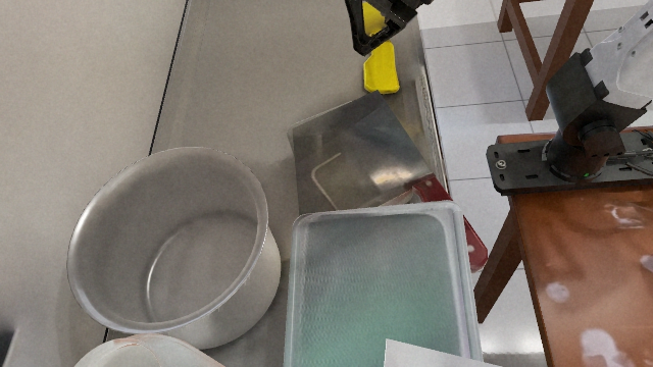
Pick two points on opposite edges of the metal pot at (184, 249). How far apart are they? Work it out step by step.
True size ≈ 20.2 cm
Edge pixels: (77, 221), (280, 265)
Size in the image = sqrt((280 - 77)^2 + (265 - 221)^2) = 208 px
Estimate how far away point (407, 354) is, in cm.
22.2
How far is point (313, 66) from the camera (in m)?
0.683
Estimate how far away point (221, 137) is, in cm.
63.2
